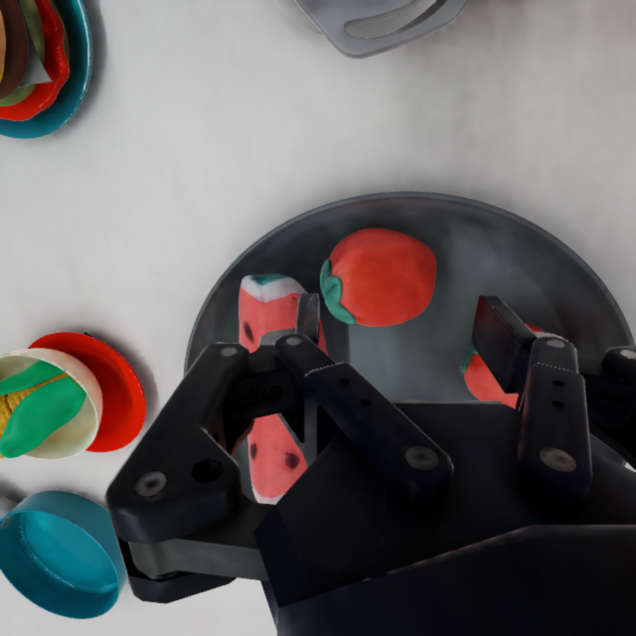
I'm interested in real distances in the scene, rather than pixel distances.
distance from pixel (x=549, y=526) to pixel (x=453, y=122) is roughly 21.3 centimetres
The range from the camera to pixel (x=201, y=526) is 7.7 centimetres.
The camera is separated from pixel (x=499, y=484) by 8.1 centimetres.
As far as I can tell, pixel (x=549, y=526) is 4.8 centimetres from the camera.
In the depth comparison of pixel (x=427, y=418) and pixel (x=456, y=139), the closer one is pixel (x=427, y=418).
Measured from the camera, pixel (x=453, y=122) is 21.6 centimetres away.
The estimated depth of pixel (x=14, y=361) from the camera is 28.4 centimetres.
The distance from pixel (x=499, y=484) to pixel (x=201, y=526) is 5.6 centimetres.
